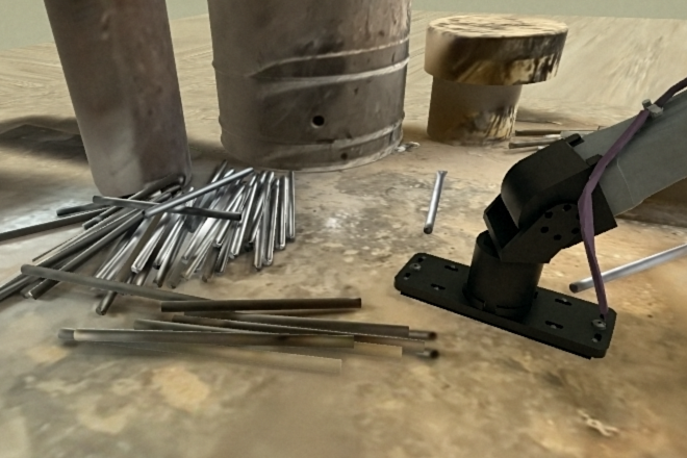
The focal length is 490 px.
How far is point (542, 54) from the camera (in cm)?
75.4
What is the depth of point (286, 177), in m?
0.78
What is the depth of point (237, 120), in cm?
81.8
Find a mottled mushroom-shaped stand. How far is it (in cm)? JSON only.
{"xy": [465, 92], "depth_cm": 82.9}
